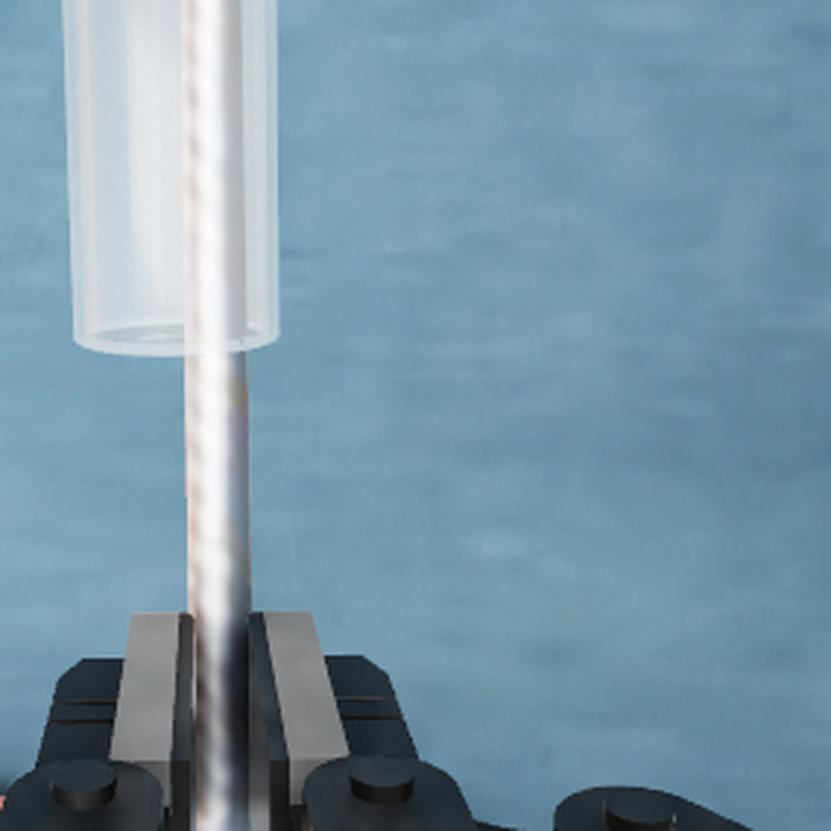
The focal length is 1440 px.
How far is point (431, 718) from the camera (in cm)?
28.7
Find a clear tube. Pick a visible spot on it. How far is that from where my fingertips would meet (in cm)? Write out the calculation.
Where the fingertips would meet: at (224, 725), depth ≈ 14.8 cm
Clear tube: at (138, 223), depth ≈ 13.5 cm
Ahead = object depth − fingertip depth = 13.5 − 14.8 = -1.3 cm
Right of the fingertips ≈ -0.8 cm
Down from the fingertips ≈ -5.1 cm
Distance = √(ahead² + right² + down²) = √((-1.3)² + (-0.8)² + (-5.1)²) = 5.3 cm
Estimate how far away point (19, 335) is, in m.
0.271
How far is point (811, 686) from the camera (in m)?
0.287
